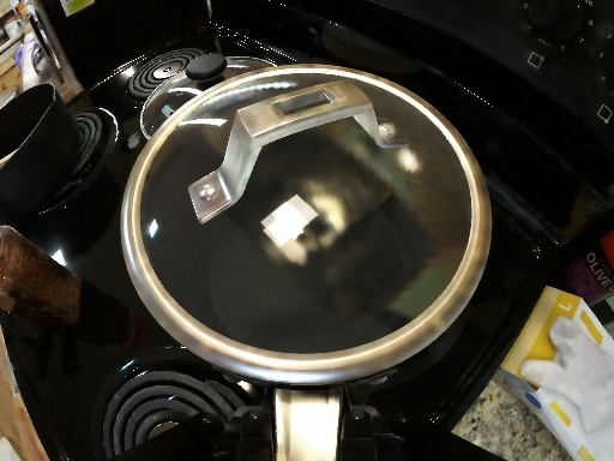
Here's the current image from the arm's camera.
What's the z-distance of the glove at 588,370 from the camera? Measure in cm. Answer: approximately 20.4 cm
between the glass lid at 336,181 and the surface at 232,85 which is further from camera Answer: the surface at 232,85
the surface at 337,42 vs the surface at 127,199, which is further away Answer: the surface at 337,42
State how much farther from the camera the surface at 132,299 is than the surface at 597,54. Measure in cm. Answer: approximately 13.3 cm
Estimate the real-world distance between the glove at 588,370 and the glass lid at 336,181. Measure in cm. Answer: approximately 33.0 cm
Please estimate how far the surface at 127,199 lies from the surface at 132,299. Measure in cm. Answer: approximately 18.6 cm
What's the distance to the surface at 178,406 from the camera position? Measure in cm. Answer: approximately 21.3 cm
